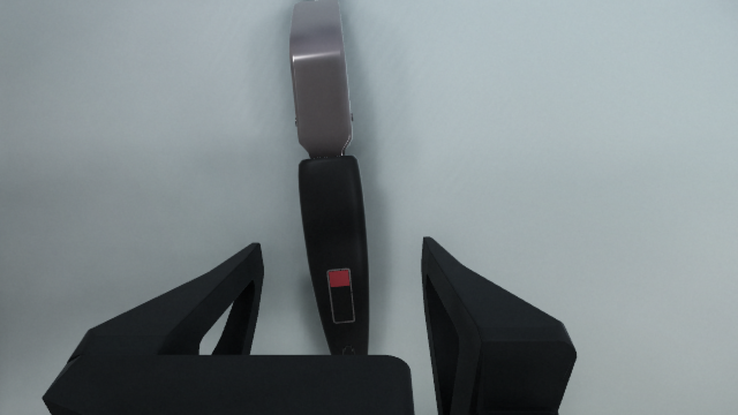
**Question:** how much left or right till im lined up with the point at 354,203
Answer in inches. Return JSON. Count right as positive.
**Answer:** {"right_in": 0.2}

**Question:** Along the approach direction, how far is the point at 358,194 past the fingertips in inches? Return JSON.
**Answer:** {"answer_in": 0.5}

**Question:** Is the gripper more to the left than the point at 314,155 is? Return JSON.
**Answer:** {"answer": false}

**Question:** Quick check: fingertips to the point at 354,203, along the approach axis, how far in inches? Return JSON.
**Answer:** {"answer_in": 0.4}

